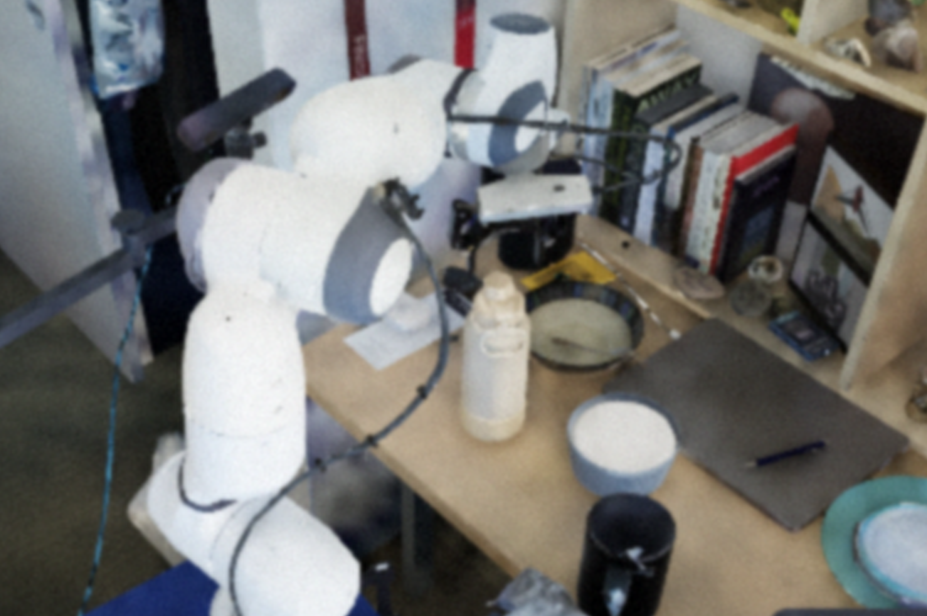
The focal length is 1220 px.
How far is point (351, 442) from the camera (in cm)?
235.5
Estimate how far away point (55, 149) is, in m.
2.657
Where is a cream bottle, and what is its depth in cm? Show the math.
Location: (486, 415)
Endpoints: (463, 373), (527, 376)
Span in pixels = √((527 - 463)² + (376 - 373)²) = 64 px
Physical span ≈ 8.8 cm
Depth = focal length × physical span / span in pixels = 1220 × 8.8 / 64 = 167.8 cm
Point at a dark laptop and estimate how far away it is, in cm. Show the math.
Location: (698, 385)
Endpoints: (660, 349), (851, 487)
Span in pixels = √((851 - 660)² + (487 - 349)²) = 236 px
Physical span ≈ 35.0 cm
Depth = focal length × physical span / span in pixels = 1220 × 35.0 / 236 = 180.9 cm
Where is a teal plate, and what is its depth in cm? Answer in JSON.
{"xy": [856, 503], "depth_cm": 165.5}
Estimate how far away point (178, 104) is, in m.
2.452
